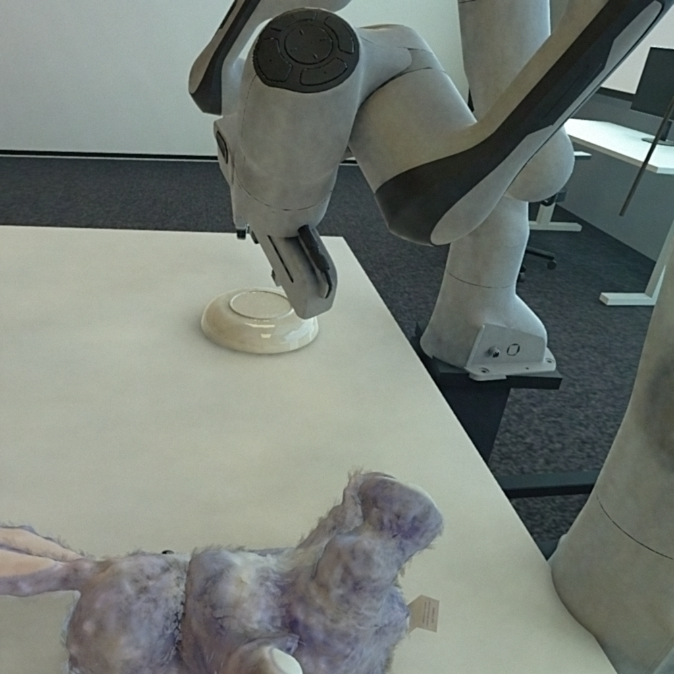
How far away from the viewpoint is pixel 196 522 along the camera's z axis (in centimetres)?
55.2

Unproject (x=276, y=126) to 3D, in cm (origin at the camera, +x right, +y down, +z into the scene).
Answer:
(-4.2, -14.5, 39.9)

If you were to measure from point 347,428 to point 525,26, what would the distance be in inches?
20.89

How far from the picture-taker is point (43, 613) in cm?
45.6

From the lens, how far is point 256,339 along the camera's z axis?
0.826 m

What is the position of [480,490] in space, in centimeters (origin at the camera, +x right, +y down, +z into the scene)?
(15.7, 16.8, 63.4)

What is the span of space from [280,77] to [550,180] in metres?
0.459

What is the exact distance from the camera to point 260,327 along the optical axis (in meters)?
0.834

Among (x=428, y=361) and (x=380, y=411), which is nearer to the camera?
(x=380, y=411)

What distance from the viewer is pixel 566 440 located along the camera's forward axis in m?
1.997

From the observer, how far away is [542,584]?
0.533 meters

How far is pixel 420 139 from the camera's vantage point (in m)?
0.419

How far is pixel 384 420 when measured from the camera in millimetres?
726

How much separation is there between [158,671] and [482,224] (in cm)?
68.8

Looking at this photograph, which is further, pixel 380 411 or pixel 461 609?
pixel 380 411

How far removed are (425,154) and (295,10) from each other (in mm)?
131

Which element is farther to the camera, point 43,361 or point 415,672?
point 43,361
